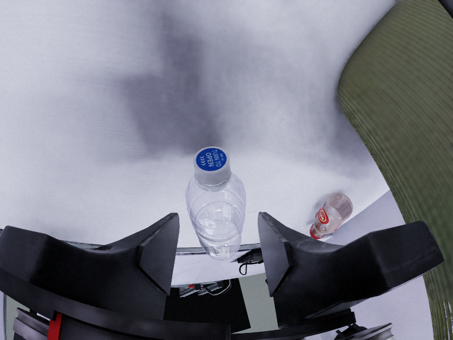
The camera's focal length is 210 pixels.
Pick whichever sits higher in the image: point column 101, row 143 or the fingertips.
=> point column 101, row 143
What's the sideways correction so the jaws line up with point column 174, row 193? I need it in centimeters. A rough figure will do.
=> left by 6 cm
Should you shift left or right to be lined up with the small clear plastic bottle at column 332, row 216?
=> right
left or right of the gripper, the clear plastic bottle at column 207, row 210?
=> left
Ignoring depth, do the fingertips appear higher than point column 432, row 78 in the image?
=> no
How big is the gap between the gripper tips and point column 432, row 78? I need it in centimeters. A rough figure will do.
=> 18 cm
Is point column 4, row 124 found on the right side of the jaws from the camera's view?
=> no
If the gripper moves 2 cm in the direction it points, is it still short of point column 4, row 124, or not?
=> yes
